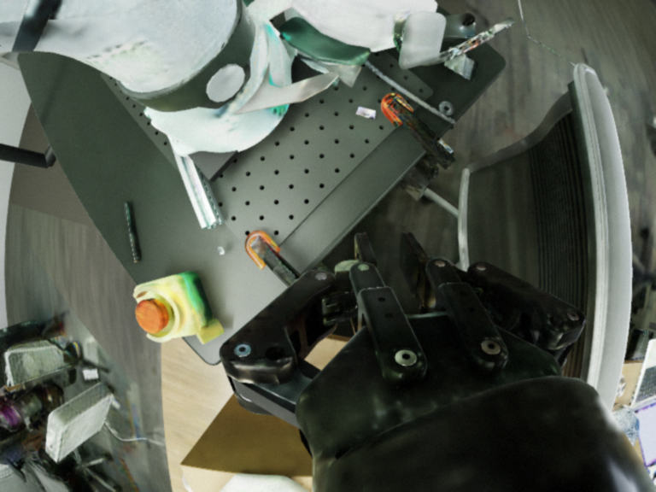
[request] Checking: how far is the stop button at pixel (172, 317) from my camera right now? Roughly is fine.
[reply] Approximately 31 centimeters
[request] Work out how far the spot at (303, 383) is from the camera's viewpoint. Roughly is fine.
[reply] Approximately 8 centimeters
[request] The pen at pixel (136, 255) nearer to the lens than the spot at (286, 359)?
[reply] No
